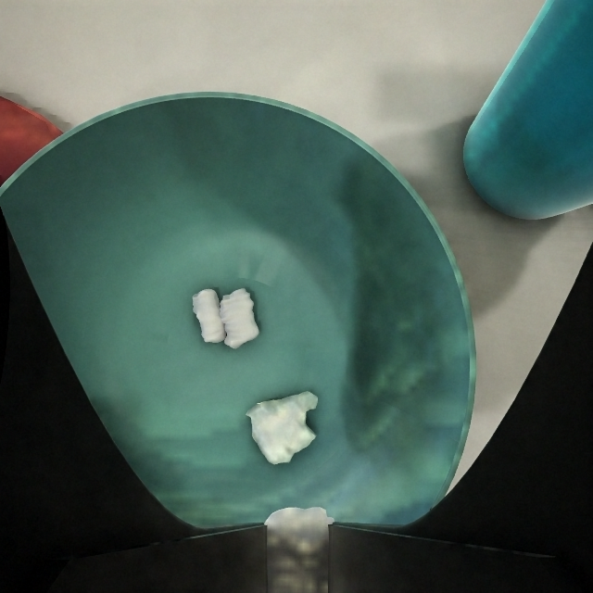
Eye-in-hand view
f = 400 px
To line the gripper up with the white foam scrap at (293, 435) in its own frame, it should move 0.1 cm to the left and 1.9 cm down.
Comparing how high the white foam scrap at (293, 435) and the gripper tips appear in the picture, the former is higher.
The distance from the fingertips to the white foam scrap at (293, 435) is 7.8 cm.
